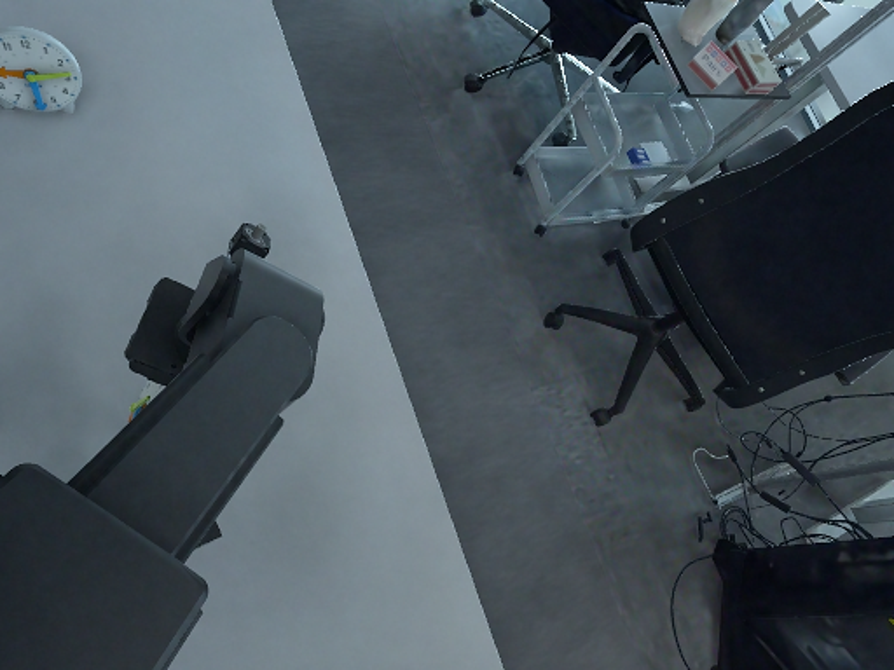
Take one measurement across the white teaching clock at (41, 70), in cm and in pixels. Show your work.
Real size ≈ 8.7 cm
Edges: (41, 31), (41, 111)
Size in the image = 111 - 31 = 80 px
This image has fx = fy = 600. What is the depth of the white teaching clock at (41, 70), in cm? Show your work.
Depth = focal length * real size / size in the image = 600 * 8.7 / 80 = 65.2 cm
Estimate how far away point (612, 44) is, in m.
1.714
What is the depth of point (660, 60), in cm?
144.3
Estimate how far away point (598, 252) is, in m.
2.046
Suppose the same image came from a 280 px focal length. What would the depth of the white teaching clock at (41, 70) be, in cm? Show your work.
Depth = focal length * real size / size in the image = 280 * 8.7 / 80 = 30.4 cm
